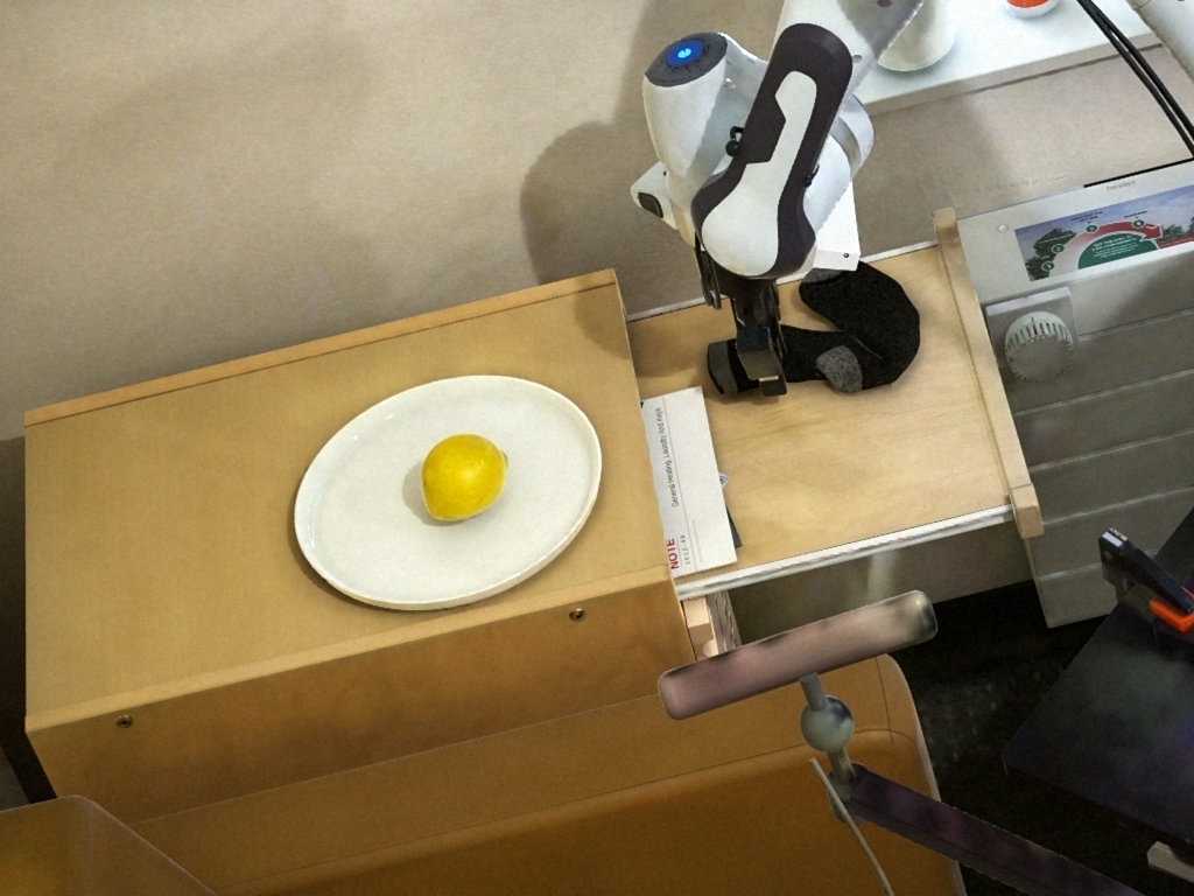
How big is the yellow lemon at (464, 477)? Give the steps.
True size ≈ 7.0 cm
Endpoints: (421, 477), (505, 477)
Size in the image = 505 - 421 = 84 px
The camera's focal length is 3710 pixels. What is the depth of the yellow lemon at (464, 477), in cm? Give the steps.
Distance from the camera = focal length · true size / size in the image = 3710 · 7.0 / 84 = 309.2 cm
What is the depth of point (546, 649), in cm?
303.0
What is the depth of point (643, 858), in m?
2.939
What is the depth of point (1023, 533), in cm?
300.8
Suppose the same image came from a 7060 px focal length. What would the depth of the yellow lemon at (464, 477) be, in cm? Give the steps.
Distance from the camera = focal length · true size / size in the image = 7060 · 7.0 / 84 = 588.3 cm
